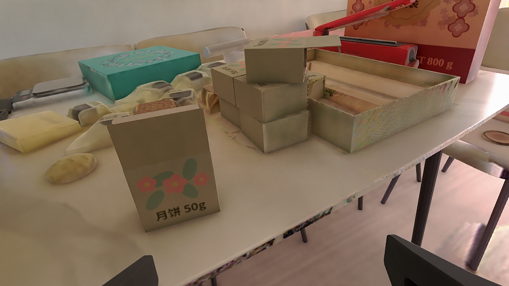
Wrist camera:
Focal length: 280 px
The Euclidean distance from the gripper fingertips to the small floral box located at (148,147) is 197 mm.
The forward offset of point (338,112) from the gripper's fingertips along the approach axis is 323 mm.
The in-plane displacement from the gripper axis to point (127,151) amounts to 125 mm to the left and 24 mm down.
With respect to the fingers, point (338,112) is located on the right.
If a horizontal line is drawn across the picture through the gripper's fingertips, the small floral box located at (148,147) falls above it.
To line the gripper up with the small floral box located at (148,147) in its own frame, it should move 108 mm to the left and 22 mm down.
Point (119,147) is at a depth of 260 mm.
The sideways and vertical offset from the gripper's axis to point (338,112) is 121 mm to the right and 32 mm down.
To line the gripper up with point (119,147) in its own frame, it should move 131 mm to the left and 19 mm down.
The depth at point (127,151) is 264 mm.
